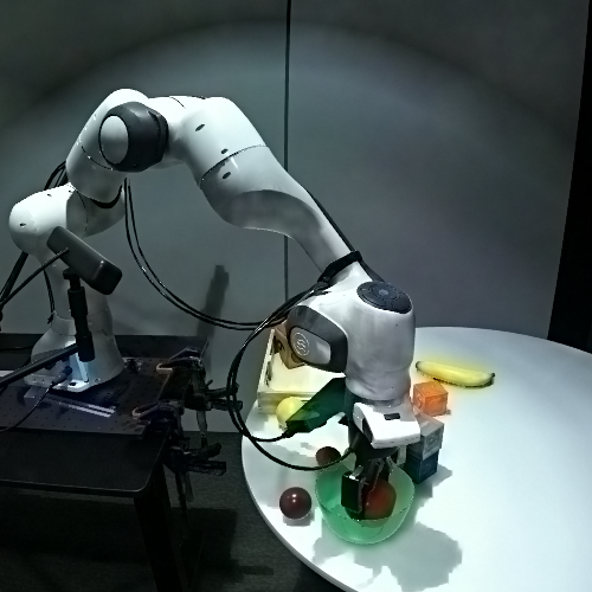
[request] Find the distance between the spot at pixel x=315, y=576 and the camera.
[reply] 1.71 metres.
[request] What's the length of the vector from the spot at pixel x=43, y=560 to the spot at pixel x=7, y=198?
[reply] 1.27 metres.
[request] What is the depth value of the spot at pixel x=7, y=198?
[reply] 2.09 metres.
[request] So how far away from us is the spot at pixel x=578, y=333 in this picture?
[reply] 2.16 metres.
